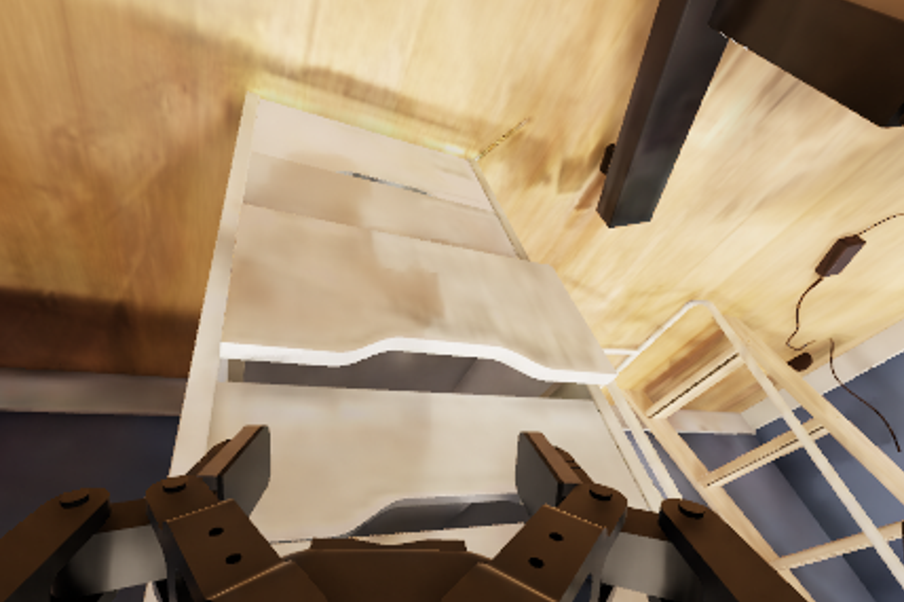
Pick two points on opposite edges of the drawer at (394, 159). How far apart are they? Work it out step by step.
True size ~ 32.1 cm
Edges: (255, 124), (477, 180)
Apparent size = sqrt((477 - 255)**2 + (180 - 124)**2) = 229 px
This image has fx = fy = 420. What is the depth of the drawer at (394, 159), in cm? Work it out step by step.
Depth = focal length * true size / apparent size = 420 * 32.1 / 229 = 58.9 cm
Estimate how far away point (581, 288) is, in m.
1.030
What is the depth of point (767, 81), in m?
0.700
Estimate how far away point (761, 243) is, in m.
1.015
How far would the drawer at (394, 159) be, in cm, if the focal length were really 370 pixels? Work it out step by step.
Depth = focal length * true size / apparent size = 370 * 32.1 / 229 = 51.9 cm
